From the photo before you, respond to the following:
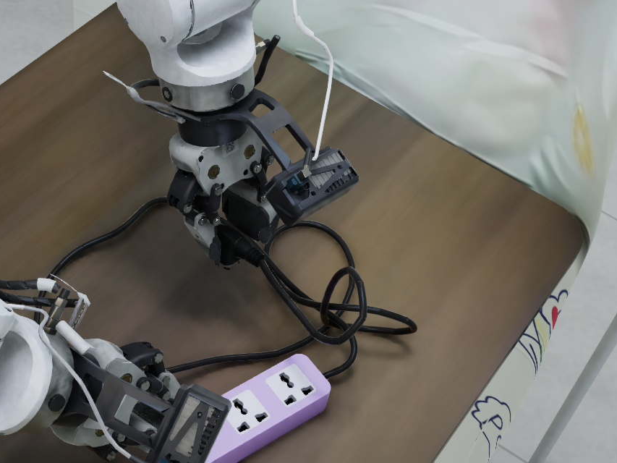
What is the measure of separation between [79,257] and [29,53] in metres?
1.342

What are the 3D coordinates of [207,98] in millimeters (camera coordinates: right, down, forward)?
(-78, -102, 878)

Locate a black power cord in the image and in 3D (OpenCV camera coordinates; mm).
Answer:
(322,307), at (13, 67, 1016)

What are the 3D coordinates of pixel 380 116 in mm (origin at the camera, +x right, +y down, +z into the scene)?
(81, -128, 1281)

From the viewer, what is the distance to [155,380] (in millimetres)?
863

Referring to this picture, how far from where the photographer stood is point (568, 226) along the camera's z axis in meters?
1.215

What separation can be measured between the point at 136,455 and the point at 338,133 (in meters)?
0.448

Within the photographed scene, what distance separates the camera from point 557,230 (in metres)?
1.209

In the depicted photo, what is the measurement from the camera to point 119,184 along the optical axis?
1.164m

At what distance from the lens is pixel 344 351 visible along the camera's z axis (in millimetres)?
1071

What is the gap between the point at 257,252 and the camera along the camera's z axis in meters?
0.984

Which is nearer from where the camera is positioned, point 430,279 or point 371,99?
point 430,279

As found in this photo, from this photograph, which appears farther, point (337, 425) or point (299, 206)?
point (337, 425)

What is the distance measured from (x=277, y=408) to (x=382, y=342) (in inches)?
5.76

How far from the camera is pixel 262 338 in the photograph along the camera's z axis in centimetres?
106.7

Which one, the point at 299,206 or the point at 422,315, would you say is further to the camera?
the point at 422,315

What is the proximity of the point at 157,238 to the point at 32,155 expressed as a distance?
16.5cm

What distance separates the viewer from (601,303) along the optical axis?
212.5 centimetres
